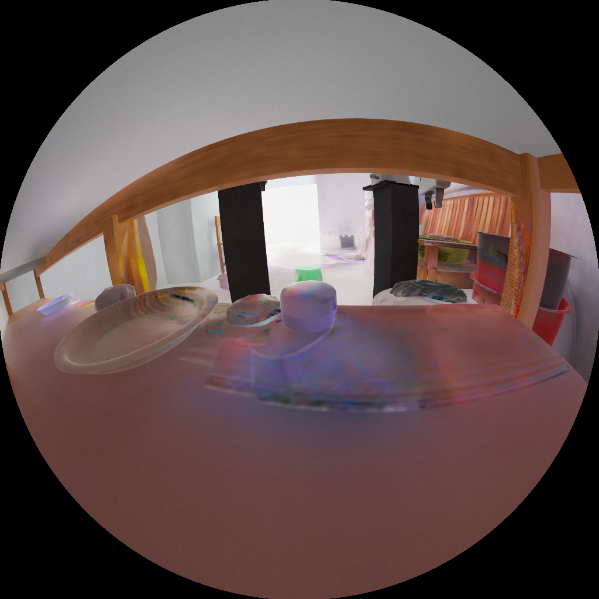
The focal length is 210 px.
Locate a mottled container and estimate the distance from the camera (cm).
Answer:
[264, 306], 24.2 cm

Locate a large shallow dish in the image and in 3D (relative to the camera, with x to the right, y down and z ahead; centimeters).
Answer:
[154, 327], at (-20.3, 4.0, 24.0)

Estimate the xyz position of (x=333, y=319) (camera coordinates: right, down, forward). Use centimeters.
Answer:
(3.6, 2.2, 21.9)

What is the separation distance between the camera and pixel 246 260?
0.66 m

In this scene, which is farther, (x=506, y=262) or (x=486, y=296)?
(x=486, y=296)

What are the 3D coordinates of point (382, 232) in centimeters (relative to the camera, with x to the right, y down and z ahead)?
(34.0, -27.3, 77.0)

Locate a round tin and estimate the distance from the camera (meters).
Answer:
(302,313), 0.201 meters

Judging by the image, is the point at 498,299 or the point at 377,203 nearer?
the point at 498,299

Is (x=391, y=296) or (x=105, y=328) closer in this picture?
(x=105, y=328)

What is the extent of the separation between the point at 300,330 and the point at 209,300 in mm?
122

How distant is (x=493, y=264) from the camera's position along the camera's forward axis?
0.38m

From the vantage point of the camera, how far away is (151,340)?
0.21m

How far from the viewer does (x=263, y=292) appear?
707 millimetres

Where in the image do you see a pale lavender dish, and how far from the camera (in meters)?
(65, 300), 0.395 meters

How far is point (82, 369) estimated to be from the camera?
0.10 m

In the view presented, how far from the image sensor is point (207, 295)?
26.6 cm

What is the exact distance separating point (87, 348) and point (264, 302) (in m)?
0.27

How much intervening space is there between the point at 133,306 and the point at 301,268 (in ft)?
4.99

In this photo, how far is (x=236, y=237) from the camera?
24.79 inches

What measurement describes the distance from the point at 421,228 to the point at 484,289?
0.87m

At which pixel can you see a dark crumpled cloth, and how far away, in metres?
(422, 291), 0.466 metres

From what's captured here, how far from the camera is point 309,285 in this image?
0.23 metres
